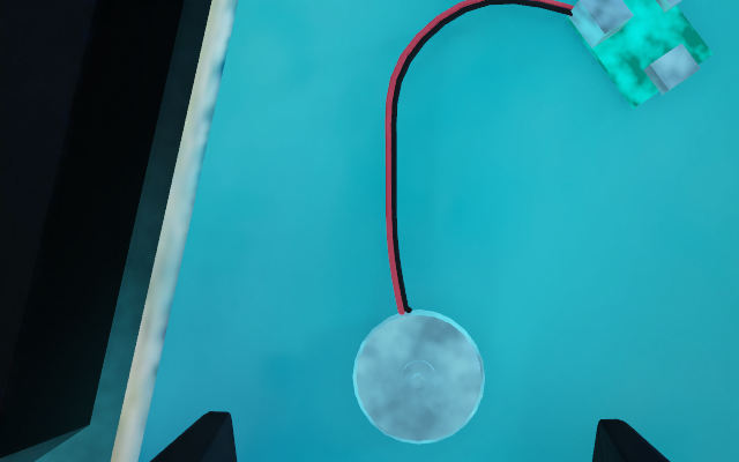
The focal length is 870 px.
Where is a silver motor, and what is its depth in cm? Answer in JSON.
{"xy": [410, 356], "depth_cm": 15.8}
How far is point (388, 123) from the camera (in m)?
0.13
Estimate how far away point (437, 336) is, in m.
0.16
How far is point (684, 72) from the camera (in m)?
0.17
